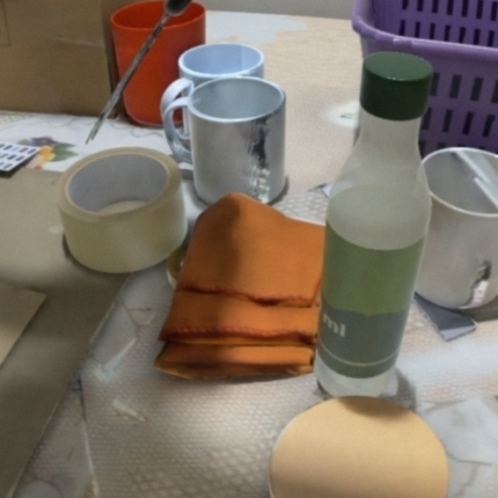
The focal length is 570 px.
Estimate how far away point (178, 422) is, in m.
0.30
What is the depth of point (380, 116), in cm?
21.7
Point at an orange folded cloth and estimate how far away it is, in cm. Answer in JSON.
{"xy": [238, 314], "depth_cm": 33.1}
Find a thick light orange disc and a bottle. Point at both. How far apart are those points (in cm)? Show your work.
Thick light orange disc: at (358, 450), depth ≈ 27.1 cm
Bottle: at (351, 317), depth ≈ 26.9 cm
Gap in the image plane ≈ 7.4 cm
Depth gap = 27.1 − 26.9 = 0.2 cm
Total distance = √(gap in the image plane² + depth gap²) = √(7.4² + 0.2²) = 7.4 cm
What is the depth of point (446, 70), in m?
0.44
